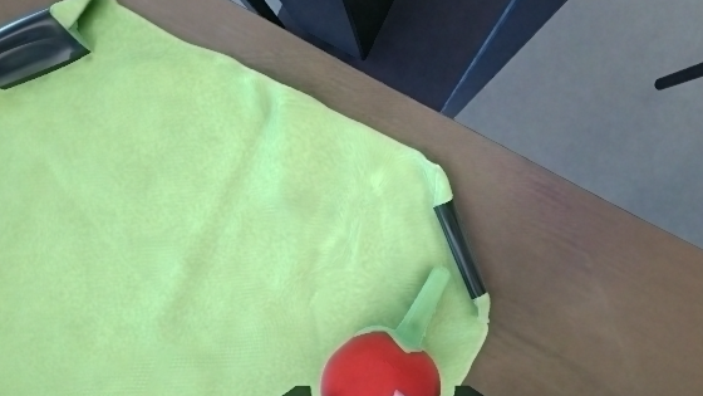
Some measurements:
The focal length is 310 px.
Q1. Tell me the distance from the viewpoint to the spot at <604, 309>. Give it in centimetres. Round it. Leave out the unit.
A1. 14

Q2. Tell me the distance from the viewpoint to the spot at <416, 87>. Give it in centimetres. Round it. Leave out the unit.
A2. 70

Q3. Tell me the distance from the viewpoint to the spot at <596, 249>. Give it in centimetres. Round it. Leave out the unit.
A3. 14

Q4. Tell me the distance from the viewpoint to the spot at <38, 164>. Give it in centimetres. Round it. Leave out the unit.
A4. 18

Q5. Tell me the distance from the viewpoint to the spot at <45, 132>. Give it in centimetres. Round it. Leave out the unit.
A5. 18

